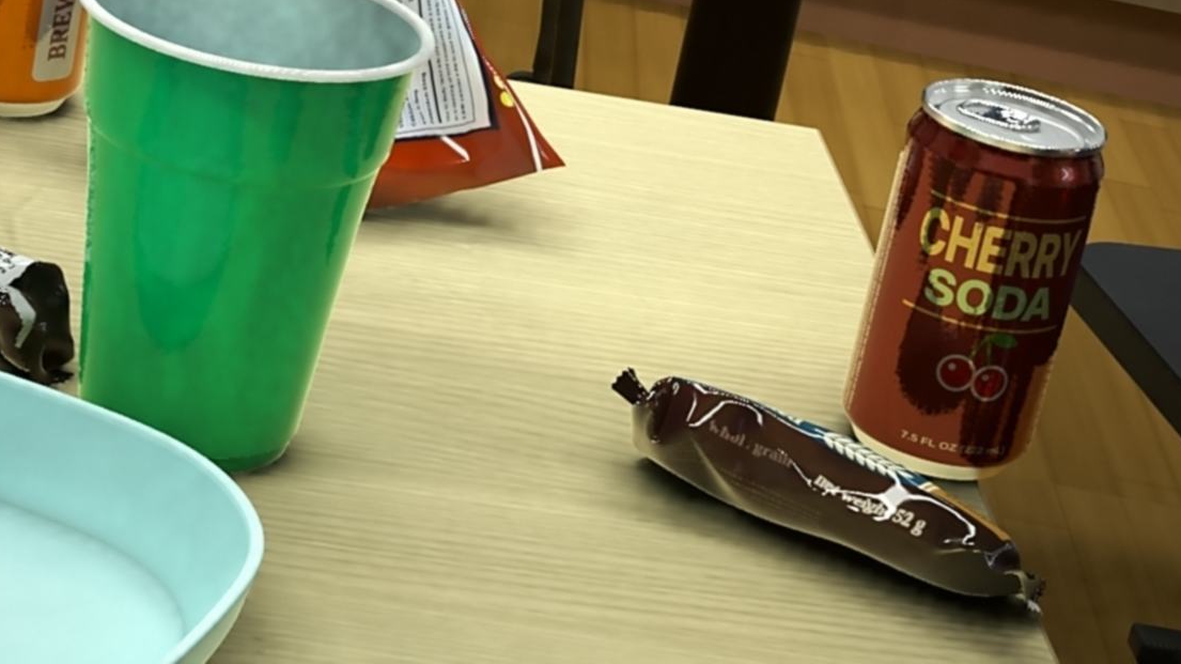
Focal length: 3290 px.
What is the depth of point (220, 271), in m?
0.832
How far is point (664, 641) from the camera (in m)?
0.824
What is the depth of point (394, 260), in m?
1.025
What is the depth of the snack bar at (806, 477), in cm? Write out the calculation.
Actual size ≈ 11.3 cm
Edges: (630, 409), (1020, 560)
Size in pixels = √((1020 - 630)² + (560 - 409)²) = 418 px
Depth = focal length · actual size / size in pixels = 3290 · 11.3 / 418 = 88.9 cm
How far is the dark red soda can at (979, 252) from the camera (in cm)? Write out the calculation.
Actual size ≈ 11.6 cm
Edges: (924, 474), (1021, 87)
Size in pixels = √((1021 - 924)² + (474 - 87)²) = 399 px
Depth = focal length · actual size / size in pixels = 3290 · 11.6 / 399 = 95.6 cm
